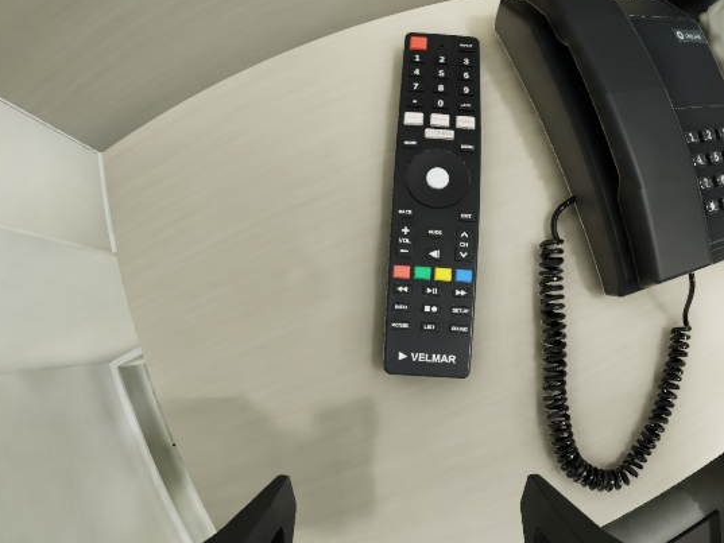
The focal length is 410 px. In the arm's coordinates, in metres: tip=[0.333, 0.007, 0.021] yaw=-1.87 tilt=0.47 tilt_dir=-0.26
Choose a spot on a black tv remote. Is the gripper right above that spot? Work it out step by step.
Black tv remote: at (444, 294)
Spot straight below the gripper: (408, 411)
Offset right in the image ≈ 0.019 m
Offset up in the image ≈ 0.064 m
Image right, in the arm's axes = (cos(yaw), sin(yaw)) = (cos(-1.87), sin(-1.87)) = (-0.295, -0.956)
Image up, in the arm's axes = (-sin(yaw), cos(yaw)) = (0.956, -0.295)
Move = offset right × image right + offset up × image up = 0.019 × (-0.295, -0.956) + 0.064 × (0.956, -0.295) = (0.056, -0.037) m
New position = tip + move = (0.333, 0.007) + (0.056, -0.037) = (0.389, -0.030) m
Distance to move = √(0.056² + (-0.037)²) = 0.067 m
Lined up (within 0.02 m)? 0.067 ≥ 0.02, so no
